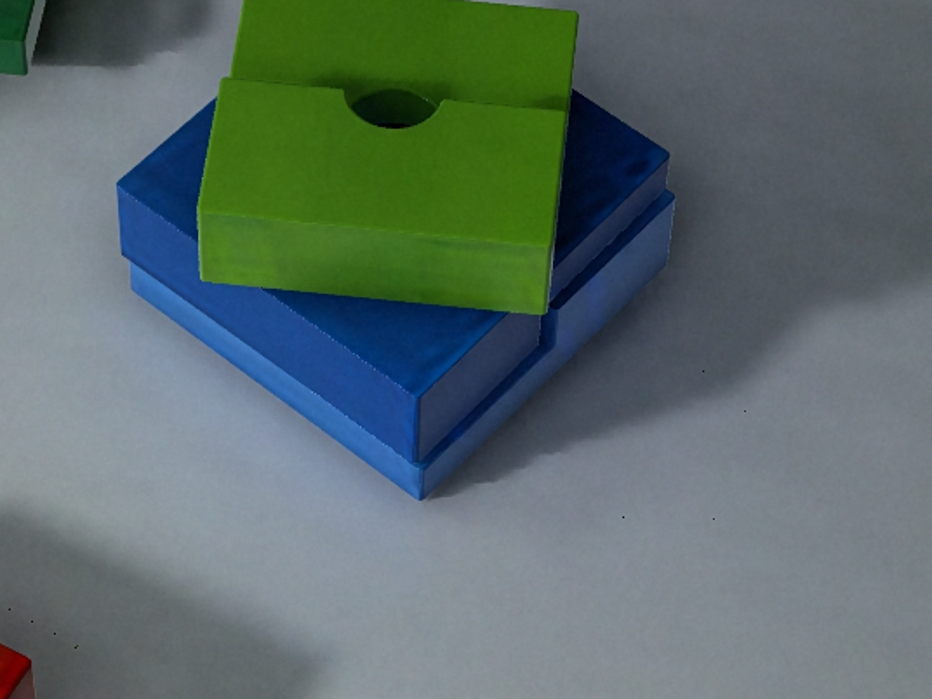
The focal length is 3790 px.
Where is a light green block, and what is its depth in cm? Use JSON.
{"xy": [353, 230], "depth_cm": 62.9}
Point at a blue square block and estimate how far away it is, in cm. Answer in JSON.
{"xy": [456, 362], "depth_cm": 63.7}
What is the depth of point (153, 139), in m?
0.70
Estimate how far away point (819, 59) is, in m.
0.72
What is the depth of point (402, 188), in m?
0.63
